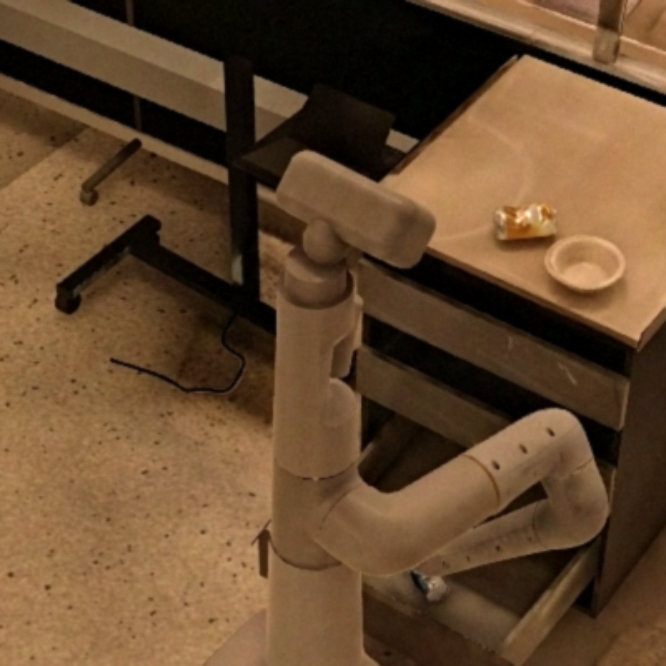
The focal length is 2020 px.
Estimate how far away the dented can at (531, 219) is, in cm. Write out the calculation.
Actual span ~ 11.7 cm
Opposite edges: (493, 224), (555, 217)
Span in pixels = sqrt((555 - 493)**2 + (224 - 217)**2) = 62 px
Distance from the camera = focal length * actual span / span in pixels = 2020 * 11.7 / 62 = 381.2 cm
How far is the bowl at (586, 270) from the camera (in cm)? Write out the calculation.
Actual span ~ 14.6 cm
Opposite edges: (544, 263), (626, 263)
Span in pixels = 626 - 544 = 82 px
Distance from the camera = focal length * actual span / span in pixels = 2020 * 14.6 / 82 = 359.7 cm
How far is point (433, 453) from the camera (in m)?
4.304
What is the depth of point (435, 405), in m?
3.957
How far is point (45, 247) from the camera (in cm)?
501.2
